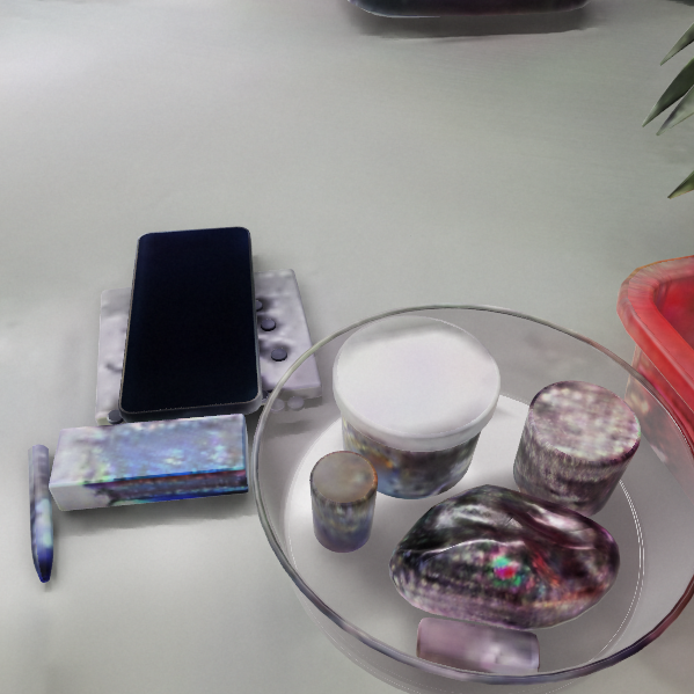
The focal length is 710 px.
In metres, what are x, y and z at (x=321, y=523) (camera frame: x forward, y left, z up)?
(0.318, 0.012, -0.080)

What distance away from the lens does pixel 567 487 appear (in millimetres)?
328

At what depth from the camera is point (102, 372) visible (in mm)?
402

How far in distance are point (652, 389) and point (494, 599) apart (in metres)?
0.129

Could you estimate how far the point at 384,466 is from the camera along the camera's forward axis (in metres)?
0.337

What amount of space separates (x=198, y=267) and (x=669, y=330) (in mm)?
280

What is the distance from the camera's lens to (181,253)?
1.527 feet

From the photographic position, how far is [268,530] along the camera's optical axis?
0.281 metres

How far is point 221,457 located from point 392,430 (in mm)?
91

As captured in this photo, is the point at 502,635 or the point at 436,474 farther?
the point at 436,474

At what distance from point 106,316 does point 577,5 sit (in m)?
0.643

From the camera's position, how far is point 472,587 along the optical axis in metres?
0.293

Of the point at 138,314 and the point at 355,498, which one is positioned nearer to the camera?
the point at 355,498

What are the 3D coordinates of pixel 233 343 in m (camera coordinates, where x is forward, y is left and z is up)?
(0.406, 0.065, 0.002)

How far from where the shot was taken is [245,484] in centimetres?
35.2

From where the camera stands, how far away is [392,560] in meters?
0.312

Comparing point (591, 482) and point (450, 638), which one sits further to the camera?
point (591, 482)
